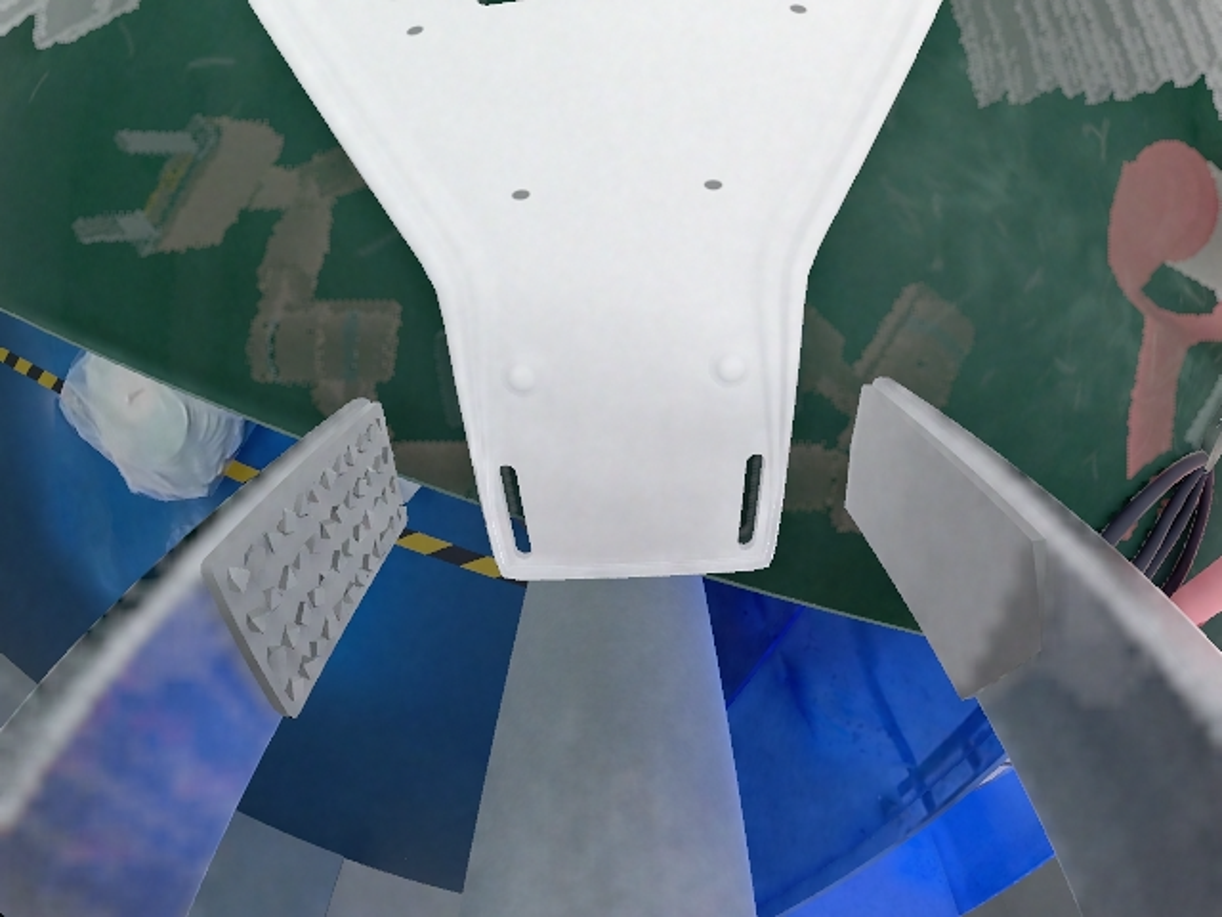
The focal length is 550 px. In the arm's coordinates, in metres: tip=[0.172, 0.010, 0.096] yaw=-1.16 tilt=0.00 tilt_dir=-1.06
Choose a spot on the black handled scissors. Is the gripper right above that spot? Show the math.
Black handled scissors: pixel (1114, 530)
Where the gripper would land: (622, 412)
Error right in the image ≈ 0.161 m
Error up in the image ≈ -0.044 m
Image right, in the arm's axes = (cos(yaw), sin(yaw)) = (cos(-1.16), sin(-1.16)) = (0.399, -0.917)
Image up, in the arm's axes = (-sin(yaw), cos(yaw)) = (0.917, 0.399)
Move = error right × image right + error up × image up = 0.161 × (0.399, -0.917) + (-0.044) × (0.917, 0.399) = (0.024, -0.165) m
New position = tip + move = (0.172, 0.010) + (0.024, -0.165) = (0.196, -0.155) m
Length of the move = √(0.024² + (-0.165)²) = 0.167 m
Lined up (within 0.02 m)? 0.167 ≥ 0.02, so no
